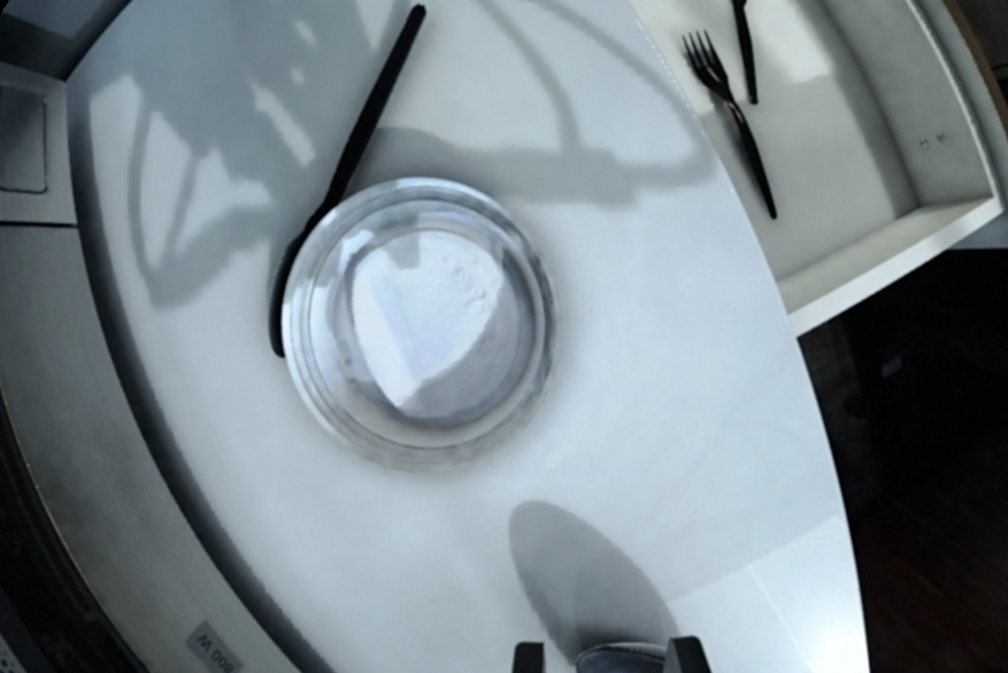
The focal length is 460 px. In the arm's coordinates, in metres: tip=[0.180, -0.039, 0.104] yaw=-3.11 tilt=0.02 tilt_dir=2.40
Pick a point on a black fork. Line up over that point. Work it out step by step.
Black fork: at (708, 75)
Spot straight below the gripper: (589, 509)
Gap right in the image ~ 0.095 m
Gap up in the image ~ 0.236 m
Image right, in the arm's axes = (cos(yaw), sin(yaw)) = (cos(-3.11), sin(-3.11)) = (-1.000, -0.032)
Image up, in the arm's axes = (-sin(yaw), cos(yaw)) = (0.032, -1.000)
Move = gap right * image right + gap up * image up = 0.095 * (-1.000, -0.032) + 0.236 * (0.032, -1.000) = (-0.087, -0.239) m
Goal = tip + move = (0.180, -0.039) + (-0.087, -0.239) = (0.093, -0.278) m
Length of the move = sqrt((-0.087)**2 + (-0.239)**2) = 0.254 m
Already lined up (within 0.02 m)? 0.254 >= 0.02, so no
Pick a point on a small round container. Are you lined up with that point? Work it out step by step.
Small round container: at (472, 356)
Spot straight below the gripper: (589, 509)
Gap right in the image ~ -0.039 m
Gap up in the image ~ 0.058 m
Image right, in the arm's axes = (cos(yaw), sin(yaw)) = (cos(-3.11), sin(-3.11)) = (-1.000, -0.032)
Image up, in the arm's axes = (-sin(yaw), cos(yaw)) = (0.032, -1.000)
Move = gap right * image right + gap up * image up = -0.039 * (-1.000, -0.032) + 0.058 * (0.032, -1.000) = (0.041, -0.057) m
Goal = tip + move = (0.180, -0.039) + (0.041, -0.057) = (0.221, -0.096) m
Length of the move = sqrt(0.041**2 + (-0.057)**2) = 0.070 m
Lined up (within 0.02 m)? 0.070 >= 0.02, so no
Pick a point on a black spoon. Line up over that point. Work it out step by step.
Black spoon: at (372, 117)
Spot straight below the gripper: (589, 509)
Gap right in the image ~ -0.076 m
Gap up in the image ~ 0.143 m
Image right, in the arm's axes = (cos(yaw), sin(yaw)) = (cos(-3.11), sin(-3.11)) = (-1.000, -0.032)
Image up, in the arm's axes = (-sin(yaw), cos(yaw)) = (0.032, -1.000)
Move = gap right * image right + gap up * image up = -0.076 * (-1.000, -0.032) + 0.143 * (0.032, -1.000) = (0.081, -0.141) m
Goal = tip + move = (0.180, -0.039) + (0.081, -0.141) = (0.261, -0.180) m
Length of the move = sqrt(0.081**2 + (-0.141)**2) = 0.163 m
Already lined up (within 0.02 m)? 0.163 >= 0.02, so no
